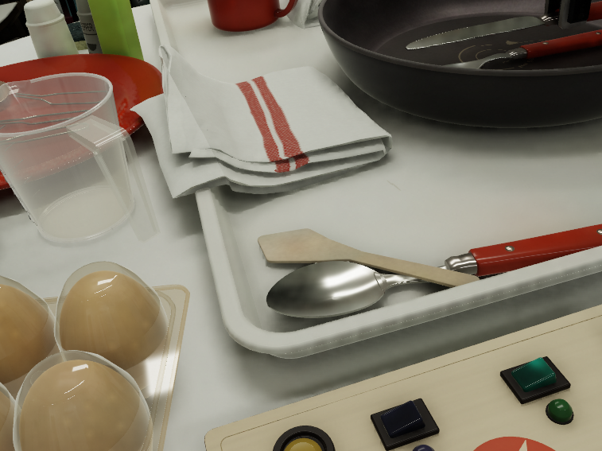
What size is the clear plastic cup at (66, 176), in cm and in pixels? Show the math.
Actual size ≈ 11.2 cm
Edge pixels: (32, 79), (89, 240)
Size in pixels = √((89 − 32)² + (240 − 79)²) = 171 px
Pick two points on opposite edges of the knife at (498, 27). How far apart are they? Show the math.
Actual size ≈ 12.2 cm
Edge pixels: (406, 46), (558, 16)
Size in pixels = √((558 − 406)² + (46 − 16)²) = 155 px
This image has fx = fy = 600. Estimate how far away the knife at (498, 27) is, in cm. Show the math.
Distance = focal length × actual size / size in pixels = 600 × 12.2 / 155 = 47.2 cm
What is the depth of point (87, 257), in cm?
37.0
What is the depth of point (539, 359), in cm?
22.8
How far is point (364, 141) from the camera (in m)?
0.411
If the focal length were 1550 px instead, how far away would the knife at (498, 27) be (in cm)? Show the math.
Distance = focal length × actual size / size in pixels = 1550 × 12.2 / 155 = 122.0 cm
